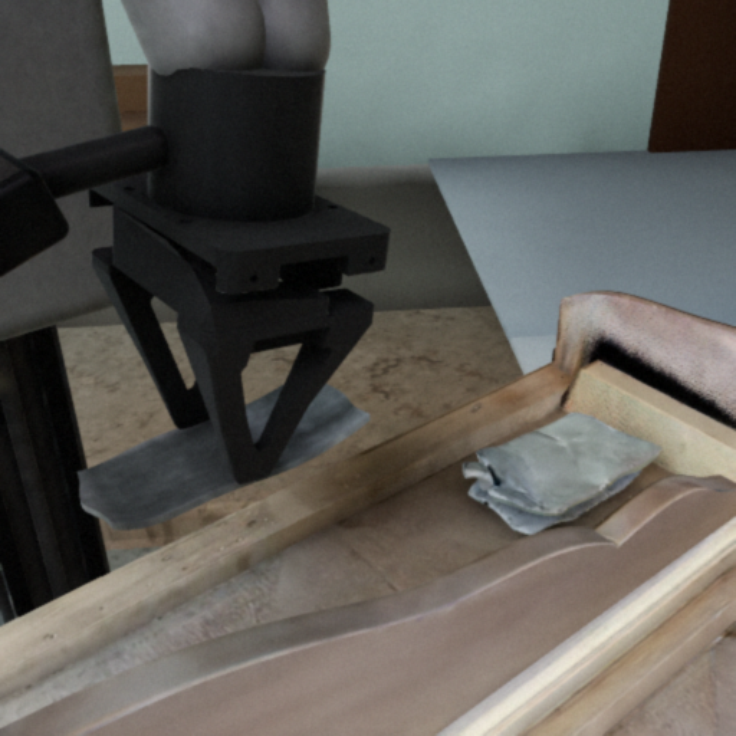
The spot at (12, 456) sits 0.726 m from the camera.
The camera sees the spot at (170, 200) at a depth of 0.281 m.
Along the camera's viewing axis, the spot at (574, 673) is 0.408 m out.
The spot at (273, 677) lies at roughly 0.287 m from the camera.
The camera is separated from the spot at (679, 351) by 0.569 m.
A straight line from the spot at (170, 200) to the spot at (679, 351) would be 0.394 m long.
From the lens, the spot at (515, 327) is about 2.286 m away.
